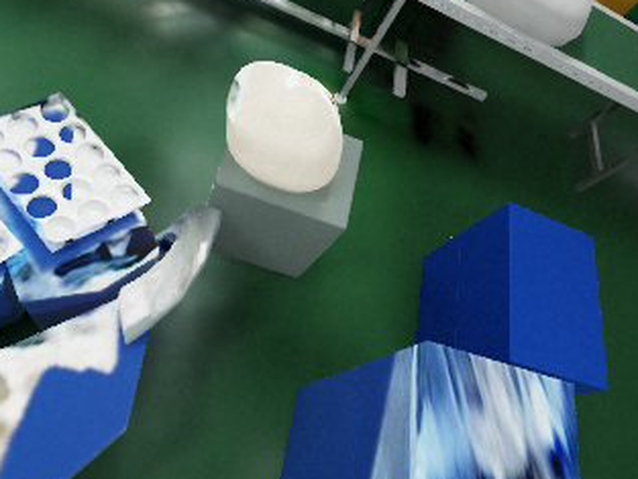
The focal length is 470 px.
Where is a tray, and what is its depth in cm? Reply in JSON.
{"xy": [90, 198], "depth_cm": 137.9}
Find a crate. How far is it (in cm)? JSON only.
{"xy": [37, 392], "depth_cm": 119.1}
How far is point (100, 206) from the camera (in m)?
1.396
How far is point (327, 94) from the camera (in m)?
1.438
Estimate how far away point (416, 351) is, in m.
1.044
